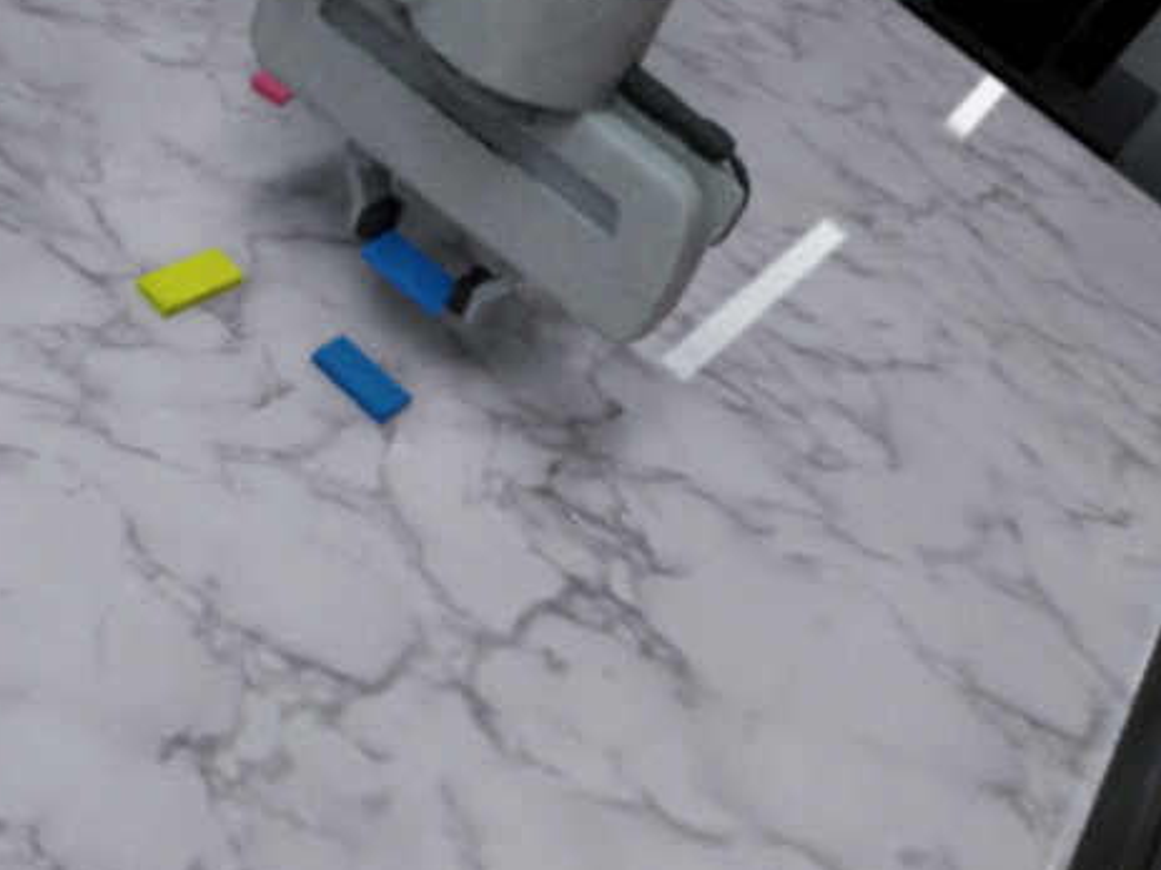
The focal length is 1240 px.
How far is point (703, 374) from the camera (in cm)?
64.2
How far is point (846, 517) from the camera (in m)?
0.615
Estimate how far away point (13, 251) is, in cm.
51.3
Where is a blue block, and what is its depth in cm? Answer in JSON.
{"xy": [397, 267], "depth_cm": 52.3}
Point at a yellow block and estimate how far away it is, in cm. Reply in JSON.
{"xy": [179, 282], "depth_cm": 52.9}
